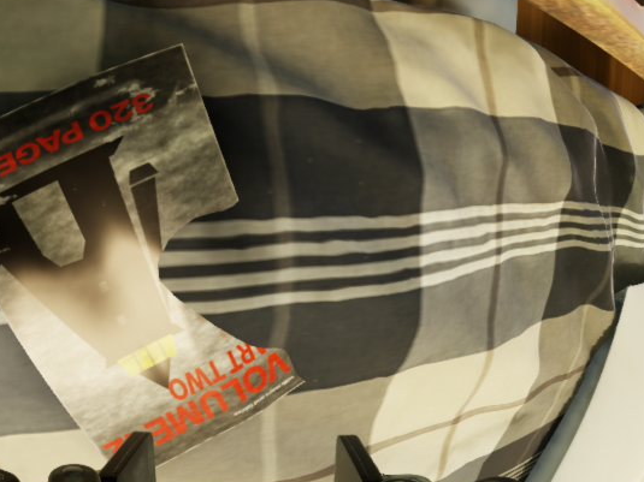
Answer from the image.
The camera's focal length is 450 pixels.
How far must I translate sideways so my jaws align with the book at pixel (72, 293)? [centimetres] No need to be exact. Answer: Left 7 centimeters
How far must the jaws travel forward to reach the level of pixel (216, 114)? [centimetres] No need to be exact. Answer: 5 centimeters
Which way and how far, on each of its three axes, should the hand travel to reach pixel (263, 231)? [centimetres] No need to be exact. Answer: Right 1 centimeter, up 8 centimeters, forward 5 centimeters
Right or left: which way to slide the gripper toward pixel (216, 114)? Answer: Left
Is the book still farther away than 4 centimeters along the line the tool tip is pointing? Answer: No
How far to the left or right of where the gripper is pointing is pixel (130, 269)? [centimetres] No need to be exact. Answer: Left 5 centimeters
